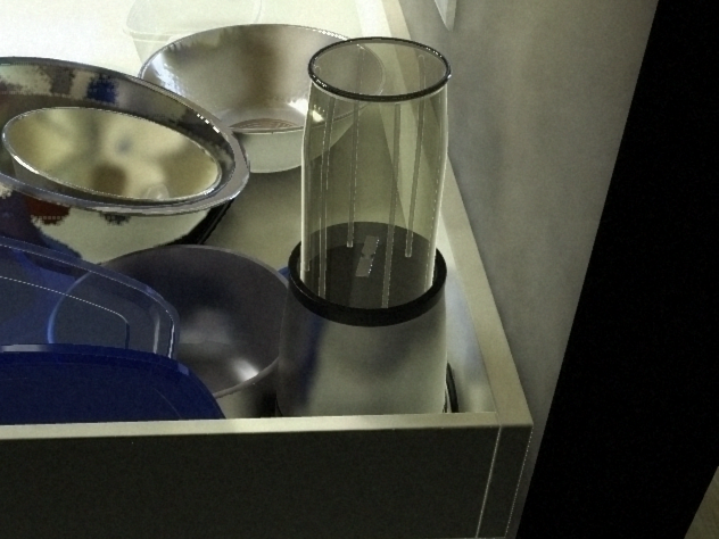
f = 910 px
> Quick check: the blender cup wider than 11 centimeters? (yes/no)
no
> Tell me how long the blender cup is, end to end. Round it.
about 16 centimeters
